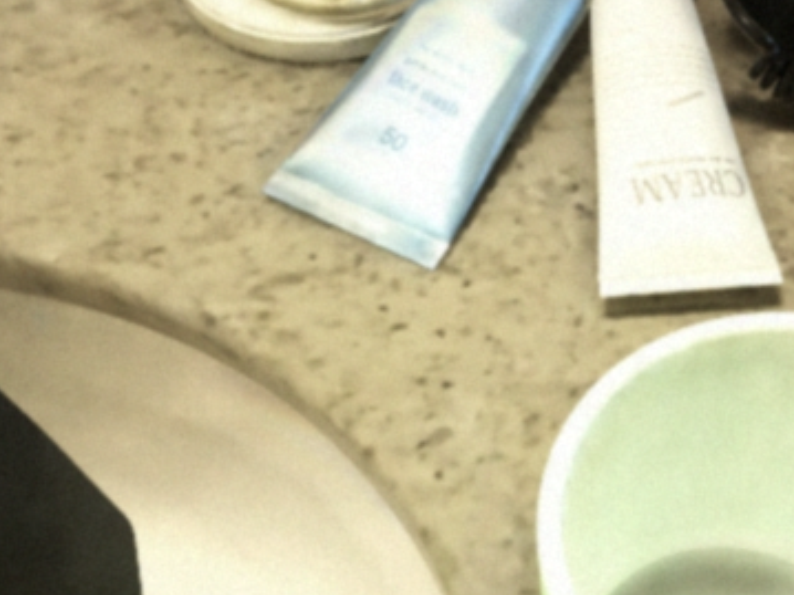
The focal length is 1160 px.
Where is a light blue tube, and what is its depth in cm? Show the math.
Location: (500, 40)
Endpoints: (367, 57), (508, 140)
Apparent size = sqrt((508 - 367)^2 + (140 - 57)^2) = 164 px
Actual size: about 4.7 cm
Depth = focal length * actual size / apparent size = 1160 * 4.7 / 164 = 33.2 cm
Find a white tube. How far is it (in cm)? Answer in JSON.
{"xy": [660, 239], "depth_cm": 28.8}
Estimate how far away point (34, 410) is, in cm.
39.4
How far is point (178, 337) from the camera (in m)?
0.306
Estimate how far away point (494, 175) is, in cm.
31.6
